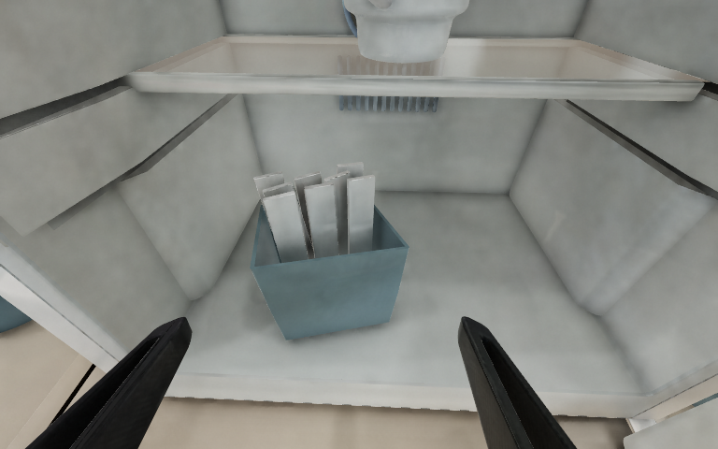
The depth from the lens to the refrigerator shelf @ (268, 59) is 17.7 centimeters.
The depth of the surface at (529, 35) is 23.4 centimeters.
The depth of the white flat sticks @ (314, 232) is 18.4 centimeters.
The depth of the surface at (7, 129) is 10.7 centimeters.
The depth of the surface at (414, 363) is 19.0 centimeters.
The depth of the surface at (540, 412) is 7.3 centimeters.
